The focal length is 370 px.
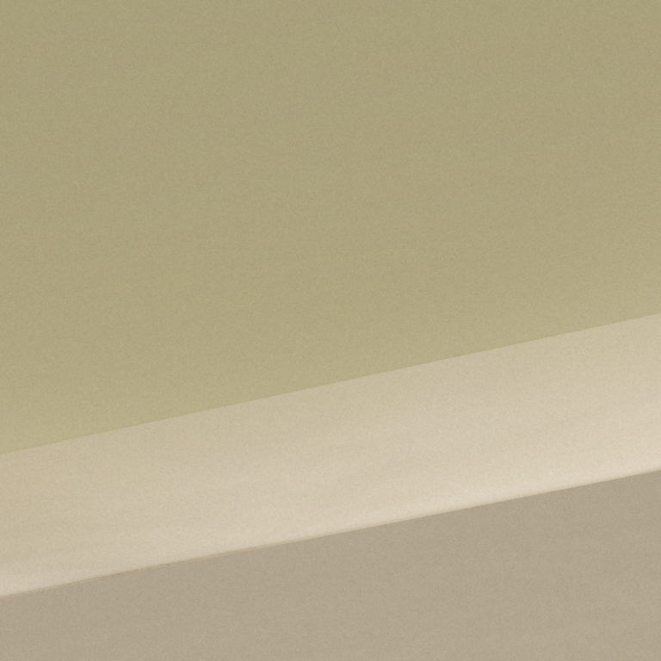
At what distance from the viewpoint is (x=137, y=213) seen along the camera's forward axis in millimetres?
80

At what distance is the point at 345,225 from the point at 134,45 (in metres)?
0.05

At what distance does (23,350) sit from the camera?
11.4cm

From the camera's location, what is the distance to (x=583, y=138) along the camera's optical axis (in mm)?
83

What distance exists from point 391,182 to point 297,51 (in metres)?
0.03

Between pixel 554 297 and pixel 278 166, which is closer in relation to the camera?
pixel 278 166

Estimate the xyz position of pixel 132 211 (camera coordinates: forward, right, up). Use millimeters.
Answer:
(80, -42, 25)

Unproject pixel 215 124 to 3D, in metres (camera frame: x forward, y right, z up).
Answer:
(0.068, -0.021, 0.037)

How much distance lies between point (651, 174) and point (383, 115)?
0.07 meters

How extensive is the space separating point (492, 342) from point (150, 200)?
140 mm

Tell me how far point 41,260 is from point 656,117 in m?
0.14

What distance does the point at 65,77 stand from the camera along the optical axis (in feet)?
0.19

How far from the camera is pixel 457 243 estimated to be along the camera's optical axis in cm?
10.5

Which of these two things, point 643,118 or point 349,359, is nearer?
point 643,118

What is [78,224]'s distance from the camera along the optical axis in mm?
80

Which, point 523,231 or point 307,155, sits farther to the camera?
point 523,231

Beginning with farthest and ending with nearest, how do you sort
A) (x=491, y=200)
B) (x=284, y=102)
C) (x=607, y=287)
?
1. (x=607, y=287)
2. (x=491, y=200)
3. (x=284, y=102)

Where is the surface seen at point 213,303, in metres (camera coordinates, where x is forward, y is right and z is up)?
(0.109, -0.034, 0.008)

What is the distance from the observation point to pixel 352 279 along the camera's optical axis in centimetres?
11.0

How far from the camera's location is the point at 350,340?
0.14 metres

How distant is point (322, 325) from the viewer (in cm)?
12.9

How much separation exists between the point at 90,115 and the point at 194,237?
0.099 feet

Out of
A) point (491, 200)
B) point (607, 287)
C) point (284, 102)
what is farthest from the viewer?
point (607, 287)
